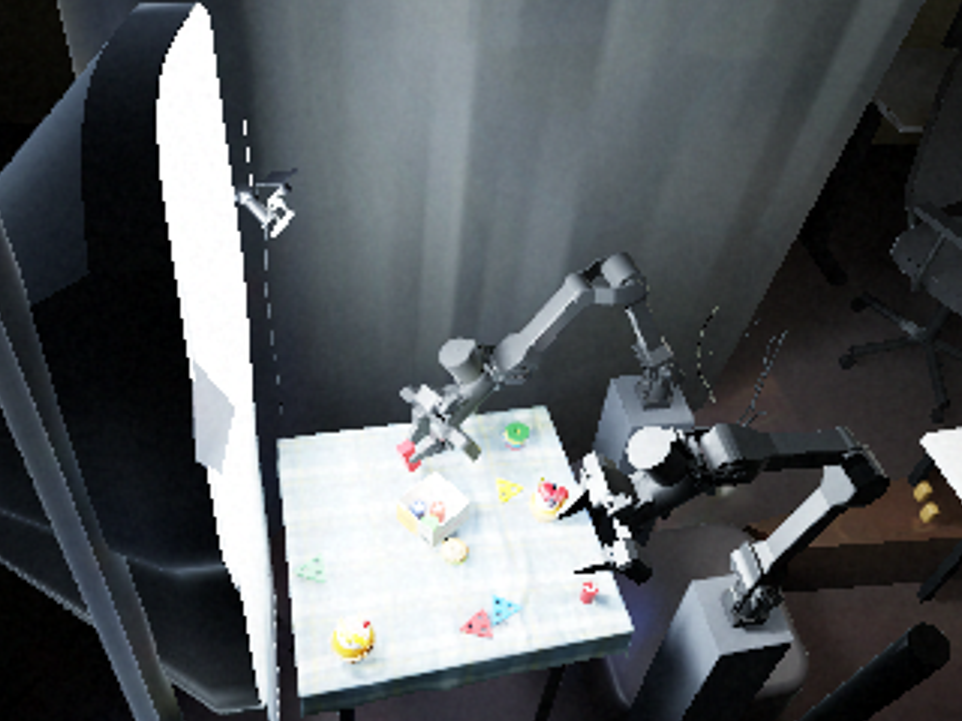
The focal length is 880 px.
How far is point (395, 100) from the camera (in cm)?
156.4
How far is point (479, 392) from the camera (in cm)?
153.1
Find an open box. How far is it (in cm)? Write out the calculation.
Location: (434, 494)
Edges: (410, 531), (453, 488)
Size in the image = √((453 − 410)² + (531 − 488)²) = 61 px
Physical size ≈ 10.6 cm
Depth = focal length × physical size / size in the image = 880 × 10.6 / 61 = 152.9 cm
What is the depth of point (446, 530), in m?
1.474
